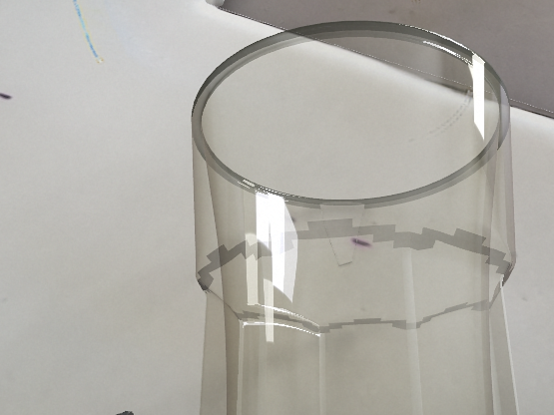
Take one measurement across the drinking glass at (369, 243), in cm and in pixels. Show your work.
Physical span ≈ 6.8 cm
Endpoints: (194, 246), (514, 241)
Span in pixels = √((514 − 194)² + (246 − 241)²) = 320 px
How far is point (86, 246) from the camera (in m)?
0.176
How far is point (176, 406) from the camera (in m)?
0.146
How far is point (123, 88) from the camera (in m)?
0.220
